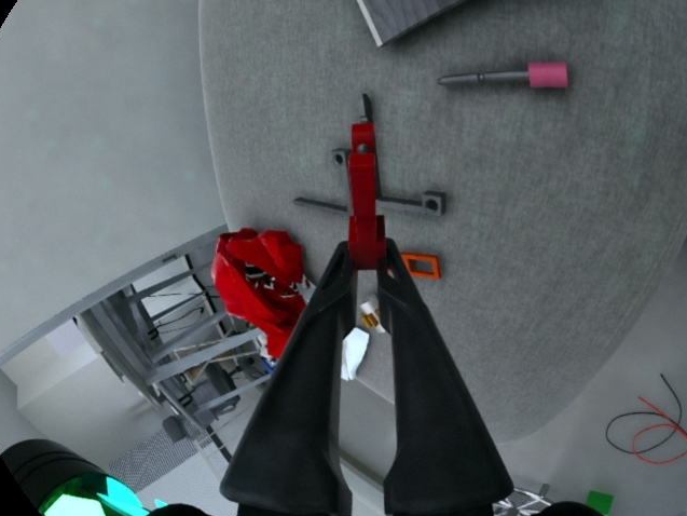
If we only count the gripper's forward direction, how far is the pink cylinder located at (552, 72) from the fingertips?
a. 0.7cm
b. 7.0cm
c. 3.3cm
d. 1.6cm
c.

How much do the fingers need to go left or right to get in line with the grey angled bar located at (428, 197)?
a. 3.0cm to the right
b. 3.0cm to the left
a.

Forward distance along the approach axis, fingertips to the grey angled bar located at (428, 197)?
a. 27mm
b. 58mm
b.

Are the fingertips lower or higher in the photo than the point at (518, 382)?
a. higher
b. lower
a.

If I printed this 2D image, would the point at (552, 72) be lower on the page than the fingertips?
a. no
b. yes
a.

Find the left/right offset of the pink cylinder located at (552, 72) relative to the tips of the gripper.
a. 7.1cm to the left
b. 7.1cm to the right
b.

